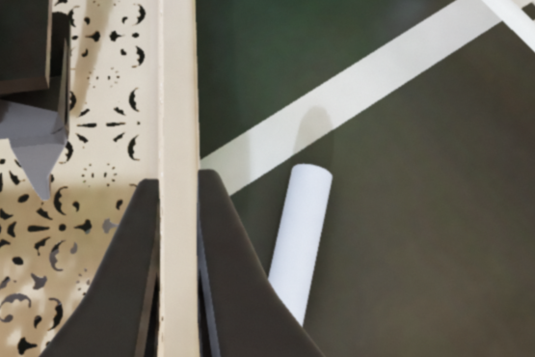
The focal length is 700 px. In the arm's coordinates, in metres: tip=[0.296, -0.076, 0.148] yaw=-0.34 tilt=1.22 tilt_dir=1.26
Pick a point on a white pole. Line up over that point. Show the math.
White pole: pixel (291, 264)
Where the gripper would land: (208, 355)
Gap right in the picture ≈ 0.036 m
Gap up in the picture ≈ 0.034 m
Picture right, in the arm's axes = (cos(yaw), sin(yaw)) = (cos(-0.34), sin(-0.34)) = (0.943, -0.333)
Picture up, in the arm's axes = (-sin(yaw), cos(yaw)) = (0.333, 0.943)
Move = gap right * picture right + gap up * picture up = 0.036 * (0.943, -0.333) + 0.034 * (0.333, 0.943) = (0.045, 0.020) m
Goal = tip + move = (0.296, -0.076) + (0.045, 0.020) = (0.341, -0.056) m
Length of the move = sqrt(0.045^2 + 0.020^2) = 0.049 m
Already lined up (within 0.02 m)? 0.049 >= 0.02, so no
